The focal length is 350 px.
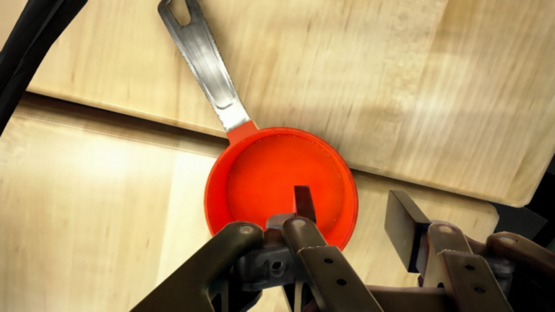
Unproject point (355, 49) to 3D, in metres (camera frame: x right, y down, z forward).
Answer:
(0.042, -0.057, 0.185)

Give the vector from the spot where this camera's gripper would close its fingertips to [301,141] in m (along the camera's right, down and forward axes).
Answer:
(-0.020, -0.033, 0.022)

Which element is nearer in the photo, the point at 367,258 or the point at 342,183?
the point at 342,183

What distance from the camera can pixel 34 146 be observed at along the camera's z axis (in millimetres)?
194

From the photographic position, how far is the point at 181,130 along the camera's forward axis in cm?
22.0

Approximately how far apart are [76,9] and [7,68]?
0.024 m

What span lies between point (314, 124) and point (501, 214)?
1108mm

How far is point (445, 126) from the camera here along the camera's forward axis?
0.656 ft

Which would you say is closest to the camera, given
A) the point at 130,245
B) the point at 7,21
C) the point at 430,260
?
the point at 430,260

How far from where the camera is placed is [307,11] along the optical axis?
0.179 m

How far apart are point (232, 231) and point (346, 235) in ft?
0.225

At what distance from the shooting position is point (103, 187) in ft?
0.666

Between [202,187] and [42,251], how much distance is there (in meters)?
0.108

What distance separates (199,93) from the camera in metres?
0.189

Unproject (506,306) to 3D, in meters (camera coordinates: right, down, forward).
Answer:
(0.053, 0.035, 0.080)

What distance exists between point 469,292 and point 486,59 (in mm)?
151

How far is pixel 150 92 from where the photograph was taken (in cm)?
18.8

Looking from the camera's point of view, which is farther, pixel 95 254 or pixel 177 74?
pixel 95 254

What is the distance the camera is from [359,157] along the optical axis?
203 millimetres

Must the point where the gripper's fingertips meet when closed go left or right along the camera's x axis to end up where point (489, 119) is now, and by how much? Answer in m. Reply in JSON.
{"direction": "right", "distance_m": 0.088}

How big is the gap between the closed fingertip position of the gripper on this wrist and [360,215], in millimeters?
49

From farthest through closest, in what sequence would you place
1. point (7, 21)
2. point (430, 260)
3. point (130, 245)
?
point (130, 245), point (7, 21), point (430, 260)

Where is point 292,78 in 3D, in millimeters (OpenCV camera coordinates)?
(8, -42, 188)

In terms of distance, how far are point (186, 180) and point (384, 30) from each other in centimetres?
13.8

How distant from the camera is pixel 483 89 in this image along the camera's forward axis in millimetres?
194

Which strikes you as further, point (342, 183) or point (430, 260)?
point (342, 183)

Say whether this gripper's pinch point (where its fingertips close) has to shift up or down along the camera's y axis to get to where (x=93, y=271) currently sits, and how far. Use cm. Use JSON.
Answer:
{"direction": "down", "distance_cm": 4.8}
